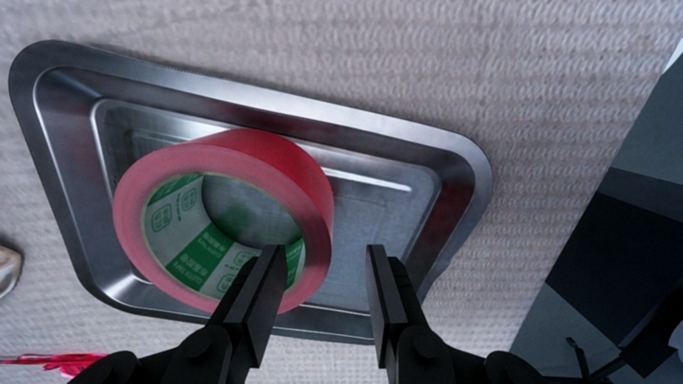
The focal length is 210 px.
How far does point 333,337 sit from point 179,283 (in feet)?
0.426

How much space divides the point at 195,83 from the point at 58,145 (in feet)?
0.294

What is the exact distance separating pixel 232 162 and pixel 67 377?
343mm

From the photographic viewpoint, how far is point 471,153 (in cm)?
11.3

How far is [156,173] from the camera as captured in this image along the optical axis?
0.085 m

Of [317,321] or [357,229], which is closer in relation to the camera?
[357,229]

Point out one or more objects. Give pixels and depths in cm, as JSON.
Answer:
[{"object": "red tape roll", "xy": [172, 259], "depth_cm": 11.1}, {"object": "red feather", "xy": [71, 371], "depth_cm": 21.2}]

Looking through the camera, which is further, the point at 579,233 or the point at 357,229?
the point at 579,233

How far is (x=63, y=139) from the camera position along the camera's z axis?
113 millimetres

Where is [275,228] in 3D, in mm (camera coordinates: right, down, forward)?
(-48, 26, 149)

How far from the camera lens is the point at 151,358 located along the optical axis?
53mm

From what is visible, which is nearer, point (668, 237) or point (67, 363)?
point (668, 237)

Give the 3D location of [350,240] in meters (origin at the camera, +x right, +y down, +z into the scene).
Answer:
(0.007, 0.036, 0.154)

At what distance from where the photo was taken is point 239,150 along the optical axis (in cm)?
8.0

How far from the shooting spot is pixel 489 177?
0.119 meters

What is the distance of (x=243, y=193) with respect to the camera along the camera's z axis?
137mm

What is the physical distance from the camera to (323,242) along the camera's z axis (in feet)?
0.319

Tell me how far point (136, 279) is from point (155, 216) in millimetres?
115
